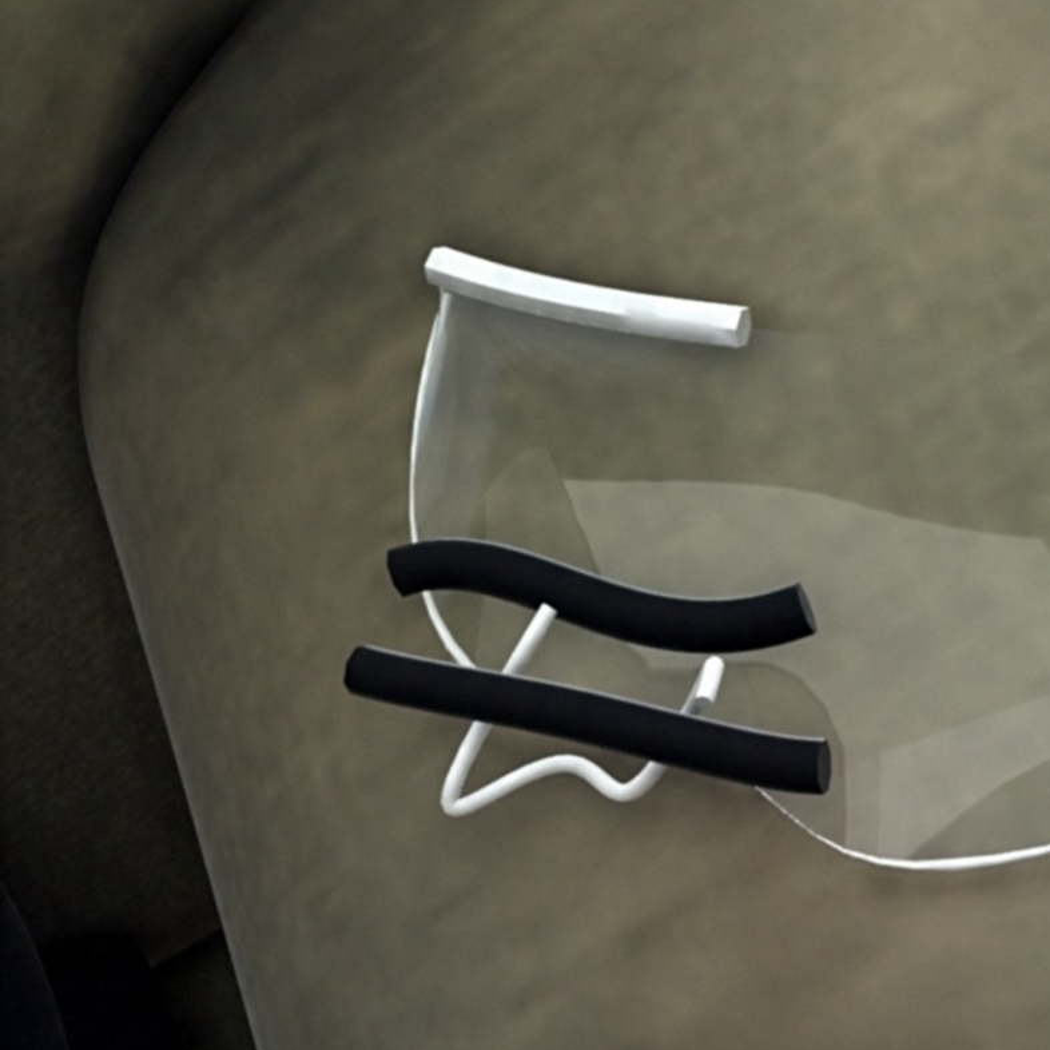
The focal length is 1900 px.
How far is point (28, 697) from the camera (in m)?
0.414
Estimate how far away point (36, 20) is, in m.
0.307
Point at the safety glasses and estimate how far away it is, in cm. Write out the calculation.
Location: (1003, 536)
Endpoints: (828, 844), (916, 346)
Size in the image = √((916 - 828)² + (844 - 346)²) = 506 px
Actual size ≈ 6.8 cm
Distance = focal length × actual size / size in the image = 1900 × 6.8 / 506 = 25.5 cm
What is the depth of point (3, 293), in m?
0.340
